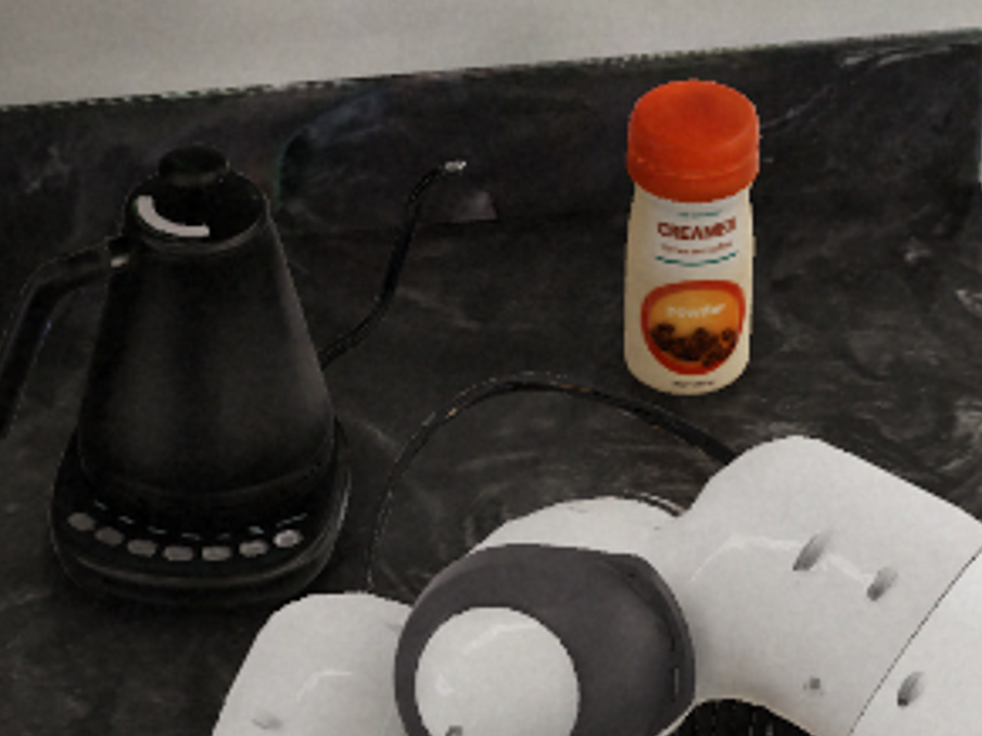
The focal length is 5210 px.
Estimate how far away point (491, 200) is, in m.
3.12
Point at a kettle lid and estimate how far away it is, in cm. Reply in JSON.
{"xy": [204, 217], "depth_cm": 279.1}
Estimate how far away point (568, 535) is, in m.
2.10
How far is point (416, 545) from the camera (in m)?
2.90
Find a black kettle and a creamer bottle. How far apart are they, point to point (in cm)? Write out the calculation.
Black kettle: at (214, 447), depth: about 283.5 cm
Creamer bottle: at (669, 275), depth: about 293.4 cm
Gap in the image plane: about 27.7 cm
Depth gap = 293.4 - 283.5 = 9.9 cm
Distance = sqrt(gap in the image plane^2 + depth gap^2) = sqrt(27.7^2 + 9.9^2) = 29.4 cm
